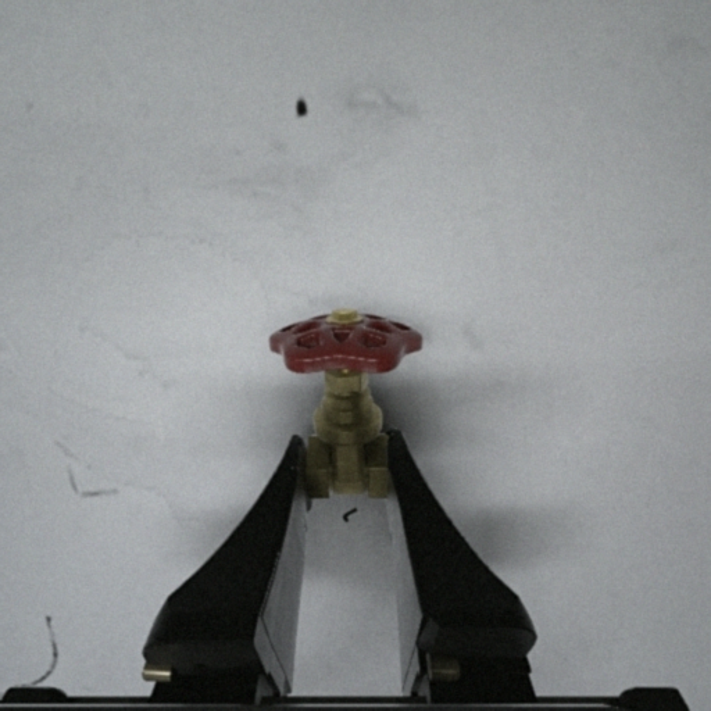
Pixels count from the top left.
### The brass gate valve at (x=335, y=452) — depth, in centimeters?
12 cm

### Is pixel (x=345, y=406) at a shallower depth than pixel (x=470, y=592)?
no

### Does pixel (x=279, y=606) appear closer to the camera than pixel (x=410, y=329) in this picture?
yes

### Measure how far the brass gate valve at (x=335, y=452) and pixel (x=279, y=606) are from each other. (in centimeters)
5 cm

